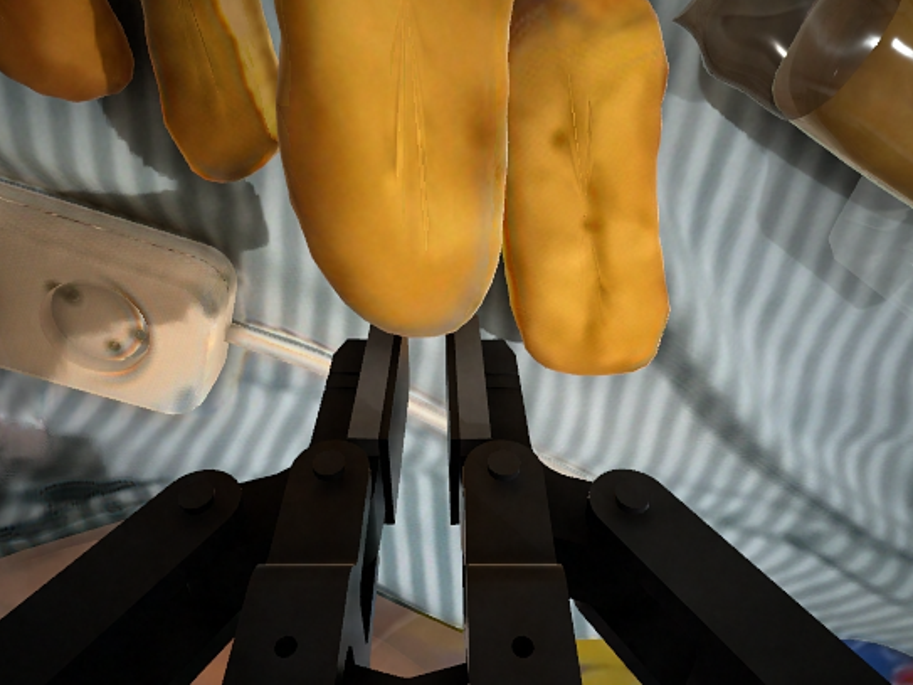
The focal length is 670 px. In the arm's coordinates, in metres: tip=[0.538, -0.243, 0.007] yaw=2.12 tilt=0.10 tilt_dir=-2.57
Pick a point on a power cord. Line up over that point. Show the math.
Power cord: at (286, 350)
Spot straight below the gripper: (435, 207)
Error right in the image: about -0.053 m
Error up in the image: about -0.051 m
Image right, in the arm's axes = (cos(yaw), sin(yaw)) = (cos(2.12), sin(2.12)) = (-0.522, 0.853)
Image up, in the arm's axes = (-sin(yaw), cos(yaw)) = (-0.853, -0.522)
Move = error right * image right + error up * image up = -0.053 * (-0.522, 0.853) + (-0.051) * (-0.853, -0.522) = (0.071, -0.019) m
New position = tip + move = (0.538, -0.243) + (0.071, -0.019) = (0.609, -0.262) m
Distance to move = sqrt(0.071^2 + (-0.019)^2) = 0.073 m
Lined up before the move (within 0.02 m)? 0.073 >= 0.02, so no
